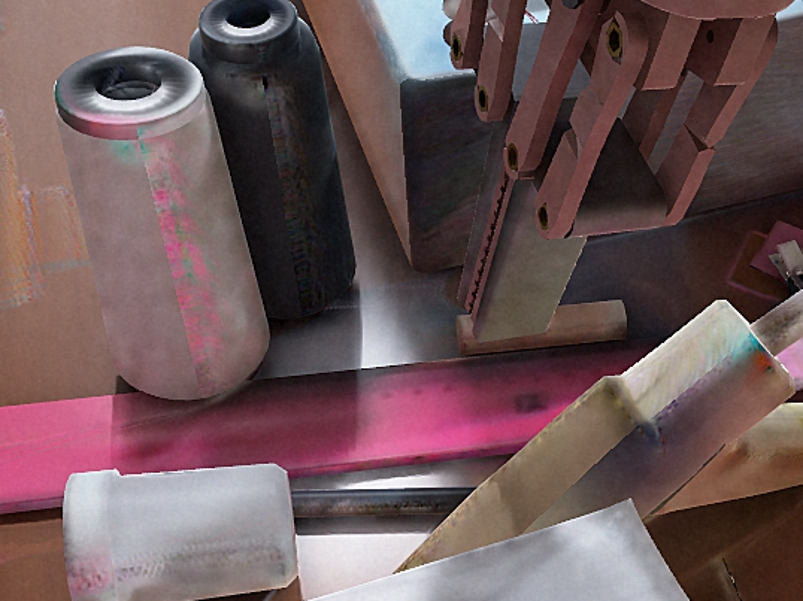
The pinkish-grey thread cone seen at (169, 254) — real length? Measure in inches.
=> About 4.4 inches
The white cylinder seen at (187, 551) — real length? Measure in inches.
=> About 2.4 inches
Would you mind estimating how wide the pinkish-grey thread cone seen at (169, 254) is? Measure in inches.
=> About 1.8 inches
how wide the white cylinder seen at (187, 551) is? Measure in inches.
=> About 1.5 inches
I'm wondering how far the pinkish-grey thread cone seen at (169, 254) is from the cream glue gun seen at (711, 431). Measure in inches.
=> About 6.6 inches
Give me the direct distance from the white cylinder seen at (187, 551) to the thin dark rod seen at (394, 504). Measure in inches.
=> About 2.7 inches
